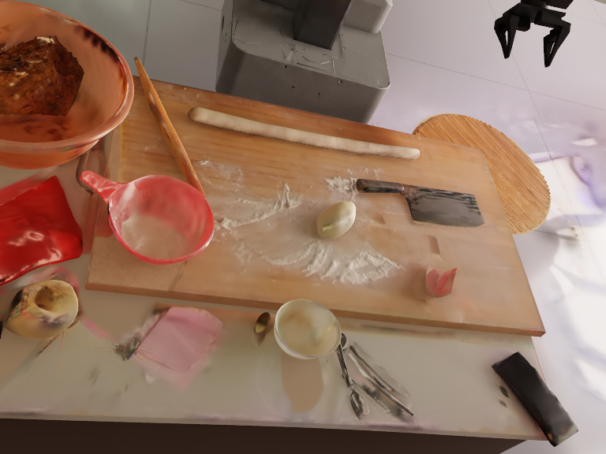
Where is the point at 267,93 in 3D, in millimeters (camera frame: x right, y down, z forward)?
(-107, -397, 1831)

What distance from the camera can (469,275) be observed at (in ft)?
3.992

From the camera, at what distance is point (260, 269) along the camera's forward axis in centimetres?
105.2

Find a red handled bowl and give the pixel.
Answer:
(150,219)

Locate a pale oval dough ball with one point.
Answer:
[326, 221]

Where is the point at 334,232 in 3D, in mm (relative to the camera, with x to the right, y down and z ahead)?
(57, 9, 1129)

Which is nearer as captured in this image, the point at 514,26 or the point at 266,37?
the point at 514,26

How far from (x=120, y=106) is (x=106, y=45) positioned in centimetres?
15.4

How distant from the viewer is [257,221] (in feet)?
3.651

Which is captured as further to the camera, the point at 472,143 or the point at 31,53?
the point at 472,143

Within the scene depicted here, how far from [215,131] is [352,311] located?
1.470 feet

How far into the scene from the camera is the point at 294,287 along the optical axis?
1.054 meters

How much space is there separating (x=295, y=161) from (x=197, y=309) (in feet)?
1.317

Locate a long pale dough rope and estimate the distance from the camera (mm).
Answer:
(225, 118), 1214 mm

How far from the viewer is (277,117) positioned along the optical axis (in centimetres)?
130.2

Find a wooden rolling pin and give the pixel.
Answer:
[186,169]

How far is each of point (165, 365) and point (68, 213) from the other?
0.301m

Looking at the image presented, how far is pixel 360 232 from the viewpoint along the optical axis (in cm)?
118.3

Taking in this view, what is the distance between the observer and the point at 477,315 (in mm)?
1161

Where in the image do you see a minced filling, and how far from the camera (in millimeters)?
[54,79], 1074 millimeters

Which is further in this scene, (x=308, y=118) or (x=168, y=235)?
(x=308, y=118)

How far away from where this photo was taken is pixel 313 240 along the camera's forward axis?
44.52 inches

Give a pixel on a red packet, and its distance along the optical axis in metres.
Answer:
(45, 214), 0.973 metres
